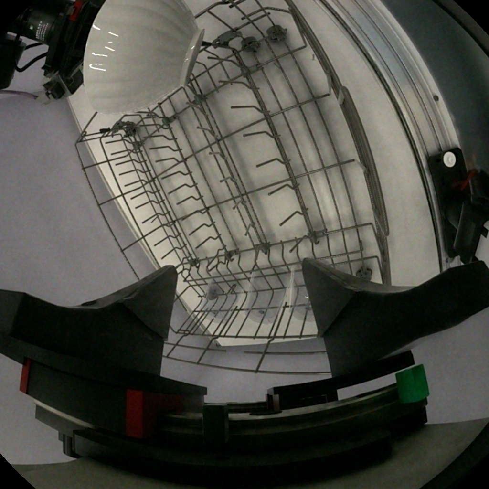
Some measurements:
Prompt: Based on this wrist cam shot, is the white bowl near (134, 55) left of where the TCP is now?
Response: yes

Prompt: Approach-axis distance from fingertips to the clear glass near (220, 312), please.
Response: Approximately 3.1 inches.

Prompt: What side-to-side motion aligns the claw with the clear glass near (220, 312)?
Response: I'd say 1.5 inches left.

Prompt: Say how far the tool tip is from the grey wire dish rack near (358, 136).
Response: 6.7 inches from the fingertips.

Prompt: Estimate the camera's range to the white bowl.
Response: 3.4 inches or so.

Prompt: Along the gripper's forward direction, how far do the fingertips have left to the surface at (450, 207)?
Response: Looks like 4.0 inches.

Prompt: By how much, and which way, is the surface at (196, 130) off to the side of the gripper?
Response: Estimate: 3.0 inches left.

